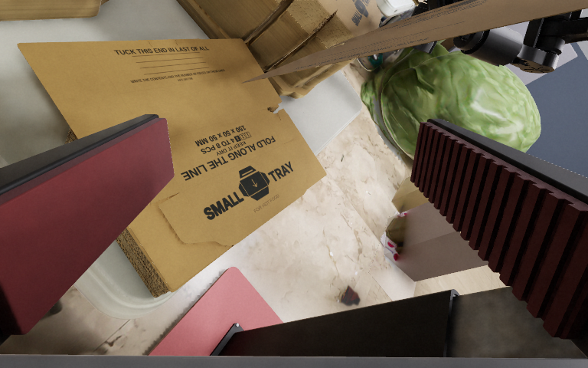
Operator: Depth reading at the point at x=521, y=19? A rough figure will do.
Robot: Its depth is about 12 cm.
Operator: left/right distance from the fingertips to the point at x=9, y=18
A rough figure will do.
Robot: 25 cm to the left, roughly.
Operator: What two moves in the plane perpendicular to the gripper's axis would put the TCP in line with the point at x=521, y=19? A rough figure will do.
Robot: Slide 9 cm to the right and 4 cm up.
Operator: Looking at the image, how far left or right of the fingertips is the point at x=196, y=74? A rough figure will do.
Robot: Probably 11 cm to the left.
